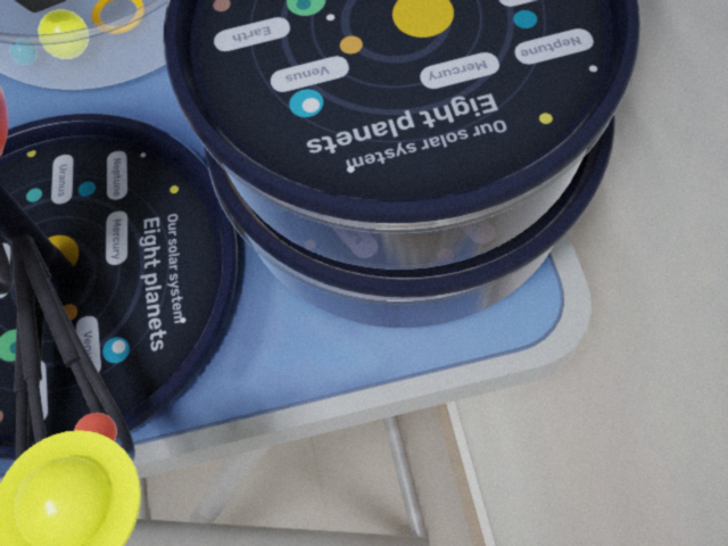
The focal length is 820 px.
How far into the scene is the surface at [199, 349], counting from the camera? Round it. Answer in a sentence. It's roughly 26 centimeters from the lens.
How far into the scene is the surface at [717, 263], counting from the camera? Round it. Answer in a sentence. It's roughly 22 centimeters from the lens.
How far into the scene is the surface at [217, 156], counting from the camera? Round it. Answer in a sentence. It's roughly 20 centimeters from the lens.
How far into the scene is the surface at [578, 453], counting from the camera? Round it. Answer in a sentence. It's roughly 41 centimeters from the lens.
